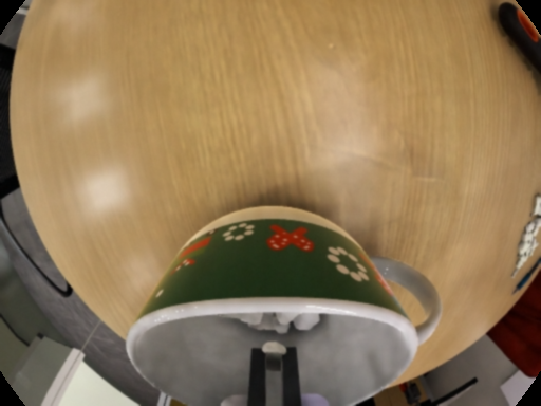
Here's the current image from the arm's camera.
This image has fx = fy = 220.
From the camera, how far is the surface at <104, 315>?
18.2 cm

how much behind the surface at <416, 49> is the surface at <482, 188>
3.3 cm

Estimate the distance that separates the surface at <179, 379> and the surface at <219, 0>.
21.3 cm

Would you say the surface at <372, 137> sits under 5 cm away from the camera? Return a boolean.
False

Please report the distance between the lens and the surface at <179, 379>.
8.4 cm

